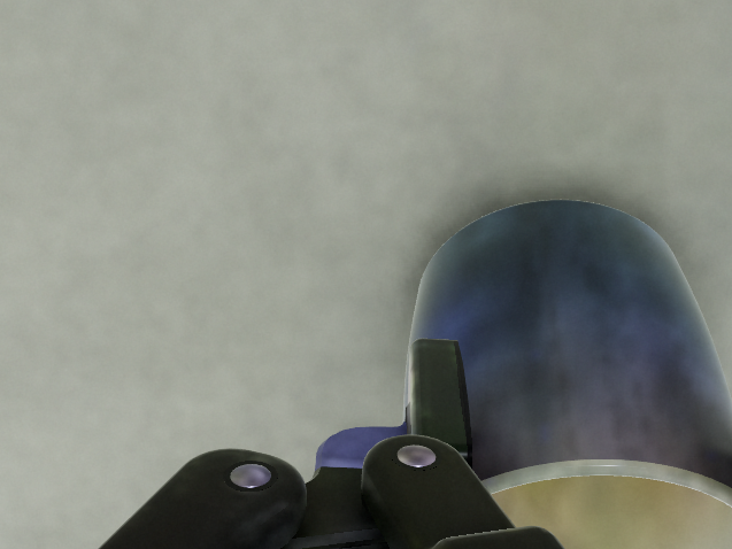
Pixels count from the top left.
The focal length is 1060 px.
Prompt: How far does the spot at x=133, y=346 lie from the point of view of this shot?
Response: 23.9 centimeters

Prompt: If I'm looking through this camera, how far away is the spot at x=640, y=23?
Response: 21.2 centimeters

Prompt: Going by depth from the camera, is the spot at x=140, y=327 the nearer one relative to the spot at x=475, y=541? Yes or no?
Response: No

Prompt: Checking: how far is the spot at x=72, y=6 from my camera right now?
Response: 21.4 centimeters

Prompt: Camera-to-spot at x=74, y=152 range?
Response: 22.4 centimeters

